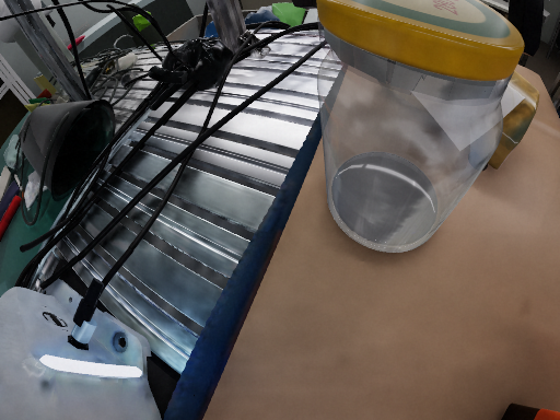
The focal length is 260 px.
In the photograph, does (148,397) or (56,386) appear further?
(148,397)

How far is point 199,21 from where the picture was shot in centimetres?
109.8

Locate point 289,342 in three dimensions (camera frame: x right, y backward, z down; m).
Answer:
(0.005, -0.137, 0.077)

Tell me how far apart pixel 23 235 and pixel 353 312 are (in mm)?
531

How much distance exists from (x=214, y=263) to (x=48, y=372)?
13.5cm

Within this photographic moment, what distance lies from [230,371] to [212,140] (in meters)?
0.202

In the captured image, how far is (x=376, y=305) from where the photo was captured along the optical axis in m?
0.136

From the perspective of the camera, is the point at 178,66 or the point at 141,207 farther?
the point at 178,66

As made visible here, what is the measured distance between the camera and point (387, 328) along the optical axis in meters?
0.128

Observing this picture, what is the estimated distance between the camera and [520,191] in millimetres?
145

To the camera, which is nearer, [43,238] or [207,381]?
[207,381]

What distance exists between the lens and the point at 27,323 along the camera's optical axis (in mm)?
98

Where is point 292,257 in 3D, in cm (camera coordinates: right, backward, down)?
(0.8, -16.1, 3.0)

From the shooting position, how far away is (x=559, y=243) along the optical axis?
118 millimetres

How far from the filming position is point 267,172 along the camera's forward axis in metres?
0.211

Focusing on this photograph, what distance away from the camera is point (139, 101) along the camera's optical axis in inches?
15.74

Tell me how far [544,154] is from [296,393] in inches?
11.77
